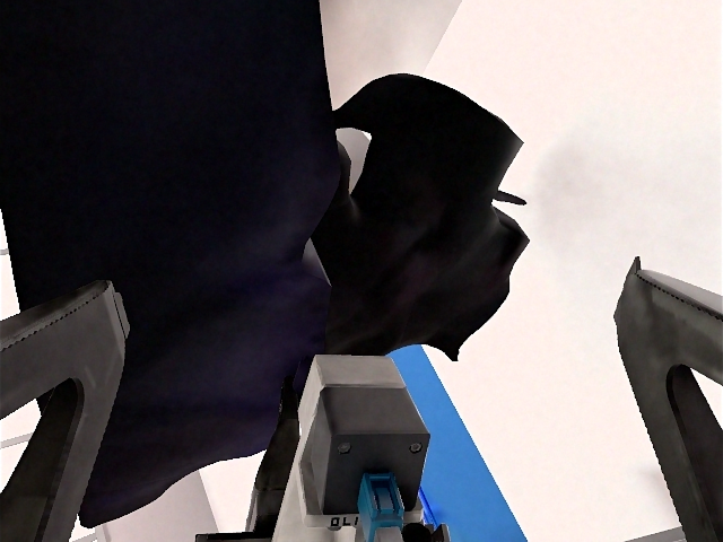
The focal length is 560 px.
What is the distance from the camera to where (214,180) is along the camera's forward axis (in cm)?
19.7

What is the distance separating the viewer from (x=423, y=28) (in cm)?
82.1

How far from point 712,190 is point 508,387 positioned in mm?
287

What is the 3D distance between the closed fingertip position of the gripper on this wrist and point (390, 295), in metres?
0.326

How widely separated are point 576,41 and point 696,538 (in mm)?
459

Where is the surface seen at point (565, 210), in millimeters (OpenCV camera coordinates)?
(182, -54, 499)

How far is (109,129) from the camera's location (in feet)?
0.597

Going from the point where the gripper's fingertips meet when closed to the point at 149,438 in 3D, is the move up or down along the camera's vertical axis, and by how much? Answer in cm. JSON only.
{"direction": "down", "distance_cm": 8.8}

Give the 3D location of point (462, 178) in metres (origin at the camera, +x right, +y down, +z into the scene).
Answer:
(0.072, -0.066, 0.399)

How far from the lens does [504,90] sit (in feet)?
1.744

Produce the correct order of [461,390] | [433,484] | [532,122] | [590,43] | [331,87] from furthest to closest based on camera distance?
[331,87] > [433,484] > [461,390] > [532,122] > [590,43]

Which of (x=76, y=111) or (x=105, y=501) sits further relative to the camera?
(x=105, y=501)

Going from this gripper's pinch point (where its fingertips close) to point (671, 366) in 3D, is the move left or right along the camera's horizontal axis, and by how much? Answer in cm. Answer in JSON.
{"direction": "right", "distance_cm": 4.7}

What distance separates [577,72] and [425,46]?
15.89 inches

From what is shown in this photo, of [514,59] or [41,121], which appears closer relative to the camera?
[41,121]

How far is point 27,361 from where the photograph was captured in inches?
2.93

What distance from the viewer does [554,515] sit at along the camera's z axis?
57.6 cm

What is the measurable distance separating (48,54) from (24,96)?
0.018m

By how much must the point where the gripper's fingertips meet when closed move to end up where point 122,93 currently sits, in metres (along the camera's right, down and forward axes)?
(-0.077, -0.061, 0.069)

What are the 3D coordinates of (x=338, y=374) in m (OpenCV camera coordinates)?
(-0.008, 0.034, 0.183)

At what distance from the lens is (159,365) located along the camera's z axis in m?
0.261

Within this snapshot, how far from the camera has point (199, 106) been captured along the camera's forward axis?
178 millimetres

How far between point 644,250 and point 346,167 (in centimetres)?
26.9

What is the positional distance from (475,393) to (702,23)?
42.0 cm

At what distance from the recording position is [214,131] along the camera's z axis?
0.604 ft

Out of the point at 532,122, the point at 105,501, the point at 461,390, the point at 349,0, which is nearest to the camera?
the point at 105,501

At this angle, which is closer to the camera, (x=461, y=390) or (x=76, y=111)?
(x=76, y=111)
